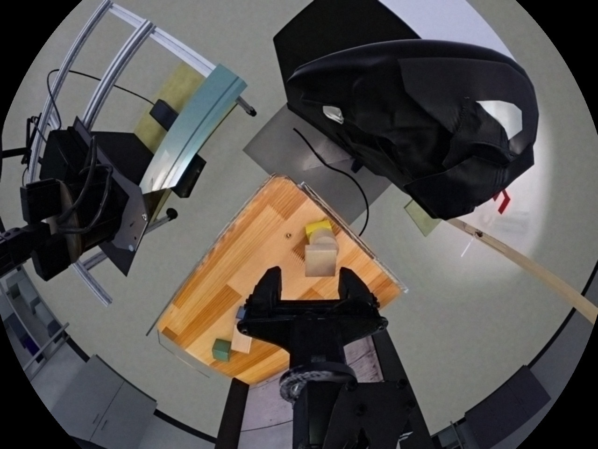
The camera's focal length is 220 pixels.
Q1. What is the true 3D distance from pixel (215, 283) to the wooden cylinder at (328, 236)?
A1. Approximately 7.6 inches.

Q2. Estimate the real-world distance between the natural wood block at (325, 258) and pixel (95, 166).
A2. Approximately 9.8 inches.

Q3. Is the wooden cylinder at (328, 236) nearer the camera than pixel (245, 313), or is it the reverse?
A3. Pixel (245, 313).

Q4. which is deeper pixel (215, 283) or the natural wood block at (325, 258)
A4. Pixel (215, 283).

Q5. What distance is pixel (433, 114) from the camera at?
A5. Approximately 8.2 inches.

